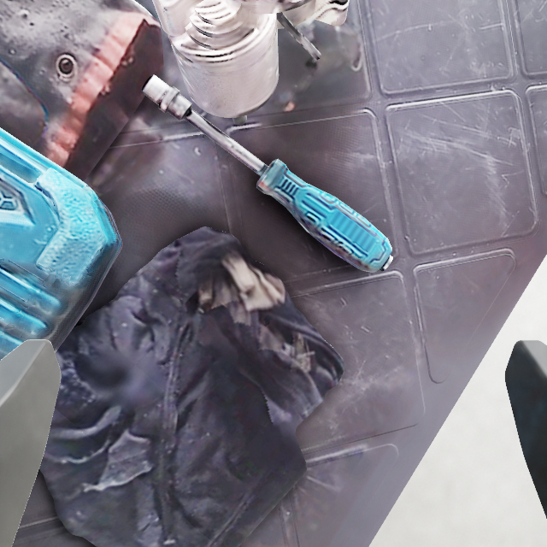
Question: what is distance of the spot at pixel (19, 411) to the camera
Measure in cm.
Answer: 9.1 cm.

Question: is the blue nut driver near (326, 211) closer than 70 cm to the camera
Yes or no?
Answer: Yes.

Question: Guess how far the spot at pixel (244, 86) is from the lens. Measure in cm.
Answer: 24.7 cm.

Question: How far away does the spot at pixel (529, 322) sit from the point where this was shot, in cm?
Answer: 111.7 cm.

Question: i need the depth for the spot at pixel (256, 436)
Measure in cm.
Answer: 31.6 cm.

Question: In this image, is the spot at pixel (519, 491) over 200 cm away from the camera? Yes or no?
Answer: No.

